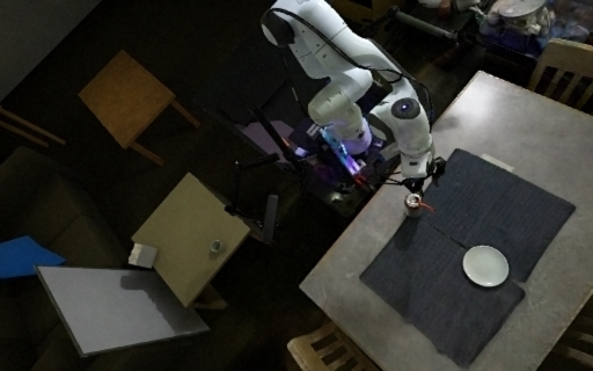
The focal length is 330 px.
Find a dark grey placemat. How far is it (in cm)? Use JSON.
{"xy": [397, 275], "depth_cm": 124.5}
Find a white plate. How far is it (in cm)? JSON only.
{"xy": [488, 263], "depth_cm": 116.4}
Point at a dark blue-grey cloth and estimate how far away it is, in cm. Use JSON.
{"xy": [519, 228], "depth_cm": 117.7}
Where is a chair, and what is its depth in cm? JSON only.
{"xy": [301, 349], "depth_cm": 115.6}
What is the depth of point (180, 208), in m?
2.059
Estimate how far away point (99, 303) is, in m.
1.733
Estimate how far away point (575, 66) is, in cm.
125.4
